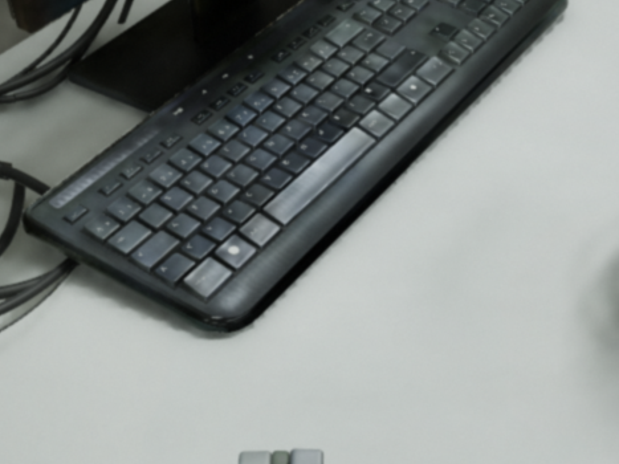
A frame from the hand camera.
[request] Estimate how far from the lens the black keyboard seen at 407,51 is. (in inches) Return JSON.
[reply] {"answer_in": 32.2}
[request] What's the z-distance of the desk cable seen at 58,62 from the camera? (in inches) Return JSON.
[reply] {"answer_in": 33.1}
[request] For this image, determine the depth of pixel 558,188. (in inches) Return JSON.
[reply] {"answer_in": 28.7}
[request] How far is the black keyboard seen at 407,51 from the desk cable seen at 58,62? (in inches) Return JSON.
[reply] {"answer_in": 10.2}
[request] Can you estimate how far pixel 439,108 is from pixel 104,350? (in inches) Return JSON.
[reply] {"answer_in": 11.4}
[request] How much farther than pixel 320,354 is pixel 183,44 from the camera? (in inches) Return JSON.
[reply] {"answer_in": 9.1}
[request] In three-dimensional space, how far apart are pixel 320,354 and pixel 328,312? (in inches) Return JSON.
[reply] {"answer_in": 1.3}
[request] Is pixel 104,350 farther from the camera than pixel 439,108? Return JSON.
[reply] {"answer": false}
